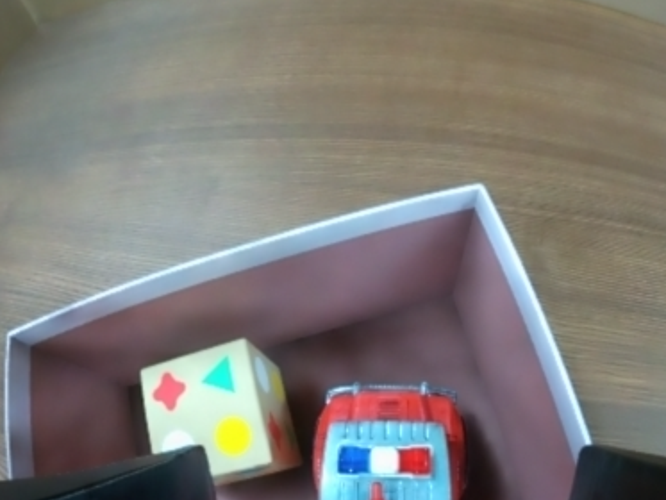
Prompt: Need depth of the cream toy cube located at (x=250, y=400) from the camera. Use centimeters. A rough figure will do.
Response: 15 cm

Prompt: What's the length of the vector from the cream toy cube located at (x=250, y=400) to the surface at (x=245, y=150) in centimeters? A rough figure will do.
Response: 18 cm

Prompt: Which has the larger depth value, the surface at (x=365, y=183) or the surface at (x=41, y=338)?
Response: The surface at (x=365, y=183)

